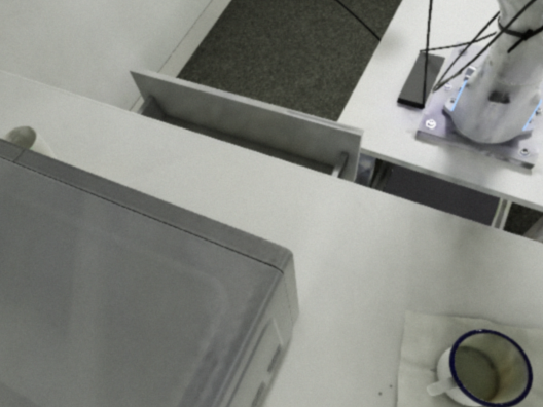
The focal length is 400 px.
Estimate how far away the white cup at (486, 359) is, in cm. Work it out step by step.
True size ≈ 9.8 cm
Opposite edges: (473, 405), (495, 331)
Apparent size = √((495 - 473)² + (405 - 331)²) = 77 px
Depth = focal length · true size / apparent size = 400 · 9.8 / 77 = 50.9 cm
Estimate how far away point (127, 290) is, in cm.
39.8
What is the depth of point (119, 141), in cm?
82.4
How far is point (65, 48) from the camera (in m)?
1.516
